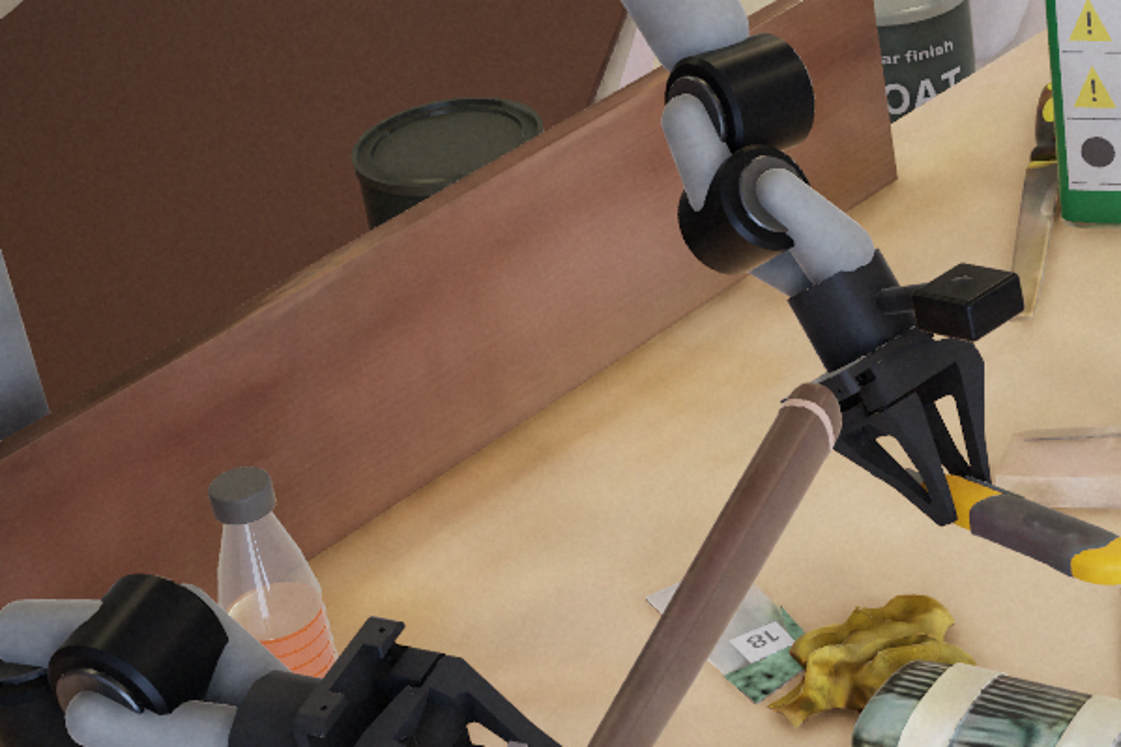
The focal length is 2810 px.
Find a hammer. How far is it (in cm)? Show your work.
Location: (667, 663)
Edges: (675, 589), (730, 621)
Size in the image = √((730 − 675)² + (621 − 589)²) = 64 px
True size ≈ 2.7 cm
Depth = focal length × true size / size in the image = 2810 × 2.7 / 64 = 118.5 cm
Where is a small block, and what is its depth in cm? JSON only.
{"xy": [1063, 472], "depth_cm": 167.3}
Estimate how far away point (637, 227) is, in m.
1.875
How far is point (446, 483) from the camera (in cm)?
179.4
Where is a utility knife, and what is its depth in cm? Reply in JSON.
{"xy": [1095, 555], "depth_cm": 143.9}
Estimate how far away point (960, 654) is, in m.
1.552
